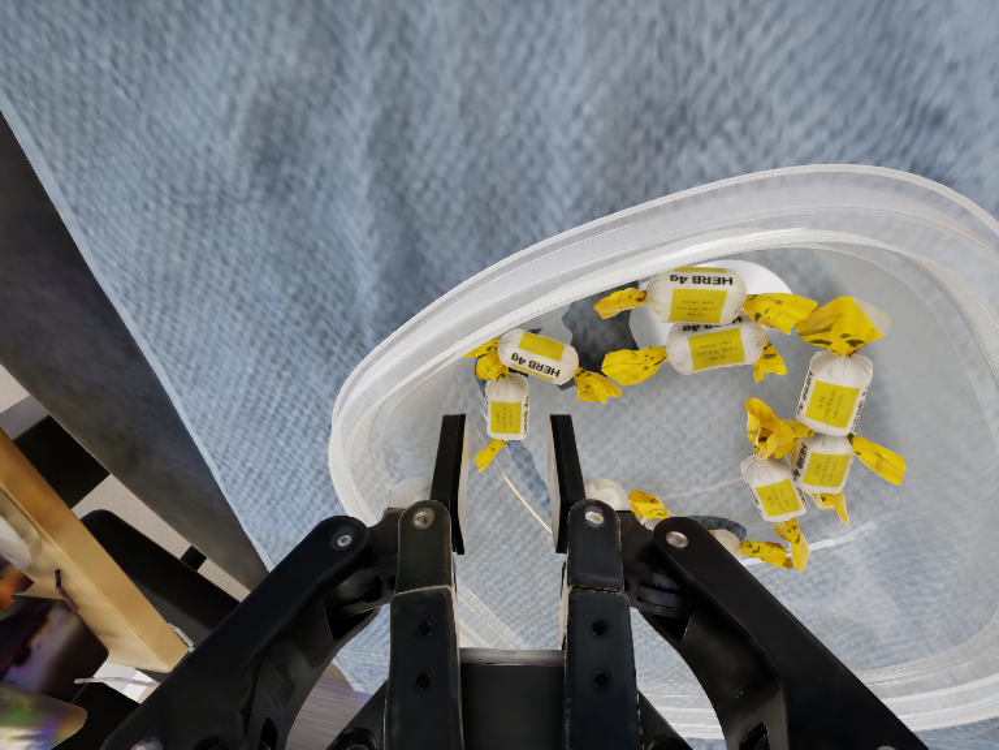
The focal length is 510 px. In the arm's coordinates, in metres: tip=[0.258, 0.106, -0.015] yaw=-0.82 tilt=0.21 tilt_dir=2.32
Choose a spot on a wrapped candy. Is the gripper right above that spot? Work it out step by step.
Wrapped candy: at (513, 410)
Spot straight below the gripper: (512, 416)
Offset right in the picture ≈ 0.001 m
Offset up in the picture ≈ 0.002 m
Picture right, in the arm's axes = (cos(yaw), sin(yaw)) = (cos(-0.82), sin(-0.82)) = (0.682, -0.731)
Picture up, in the arm's axes = (-sin(yaw), cos(yaw)) = (0.731, 0.682)
Move = offset right × picture right + offset up × picture up = 0.001 × (0.682, -0.731) + 0.002 × (0.731, 0.682) = (0.002, 0.001) m
Target = tip + move = (0.258, 0.106) + (0.002, 0.001) = (0.260, 0.107) m
Length of the move = √(0.002² + 0.001²) = 0.002 m
Lined up (within 0.02 m)? 0.002 < 0.02, so yes
